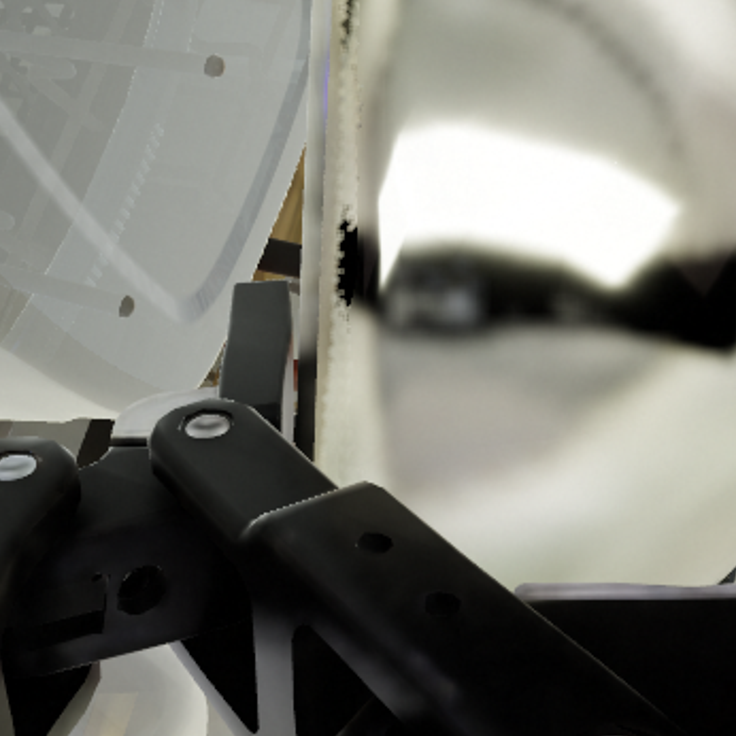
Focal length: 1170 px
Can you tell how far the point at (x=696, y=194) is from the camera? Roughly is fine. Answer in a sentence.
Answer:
That's 16 cm.
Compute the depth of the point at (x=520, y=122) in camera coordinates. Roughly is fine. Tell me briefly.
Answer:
Somewhere near 15 cm.
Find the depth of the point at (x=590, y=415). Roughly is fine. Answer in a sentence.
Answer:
It's 17 cm away.
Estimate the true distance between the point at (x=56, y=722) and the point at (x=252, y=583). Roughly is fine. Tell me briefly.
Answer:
About 3 cm apart.
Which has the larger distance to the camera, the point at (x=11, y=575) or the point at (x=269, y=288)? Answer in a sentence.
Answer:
The point at (x=269, y=288), it's more distant.
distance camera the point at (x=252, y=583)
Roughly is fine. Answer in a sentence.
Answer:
The depth is 10 cm.
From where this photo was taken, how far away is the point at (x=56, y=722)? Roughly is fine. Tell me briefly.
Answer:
About 12 cm.
